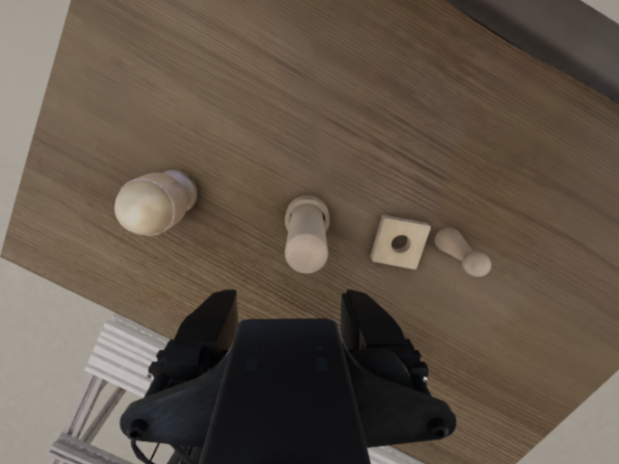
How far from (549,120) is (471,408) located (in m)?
0.313

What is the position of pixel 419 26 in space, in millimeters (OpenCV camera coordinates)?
(87, -167, 237)

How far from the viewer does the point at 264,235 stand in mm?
301

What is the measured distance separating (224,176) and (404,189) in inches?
6.62

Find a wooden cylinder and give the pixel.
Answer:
(299,250)

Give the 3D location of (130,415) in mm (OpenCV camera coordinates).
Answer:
(-55, 55, 95)

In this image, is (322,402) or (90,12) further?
(90,12)

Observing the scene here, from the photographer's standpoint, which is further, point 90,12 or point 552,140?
point 552,140

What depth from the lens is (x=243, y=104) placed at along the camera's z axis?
0.256m

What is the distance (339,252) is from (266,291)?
0.087 meters

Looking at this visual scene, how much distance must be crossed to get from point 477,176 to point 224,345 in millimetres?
260

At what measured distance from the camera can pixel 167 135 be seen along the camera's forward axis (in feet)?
0.869

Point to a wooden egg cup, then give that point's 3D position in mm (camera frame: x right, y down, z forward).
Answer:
(182, 197), at (-106, -30, 243)

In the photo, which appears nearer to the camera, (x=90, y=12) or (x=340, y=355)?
(x=340, y=355)

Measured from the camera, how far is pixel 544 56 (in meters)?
0.249

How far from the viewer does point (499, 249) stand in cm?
30.7

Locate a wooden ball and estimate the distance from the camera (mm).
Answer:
(150, 207), 213 mm

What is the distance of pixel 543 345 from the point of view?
34.6 centimetres

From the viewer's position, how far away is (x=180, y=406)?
9.5cm

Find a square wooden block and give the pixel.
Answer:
(402, 228)

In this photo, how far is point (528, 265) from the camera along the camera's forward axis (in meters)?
0.314
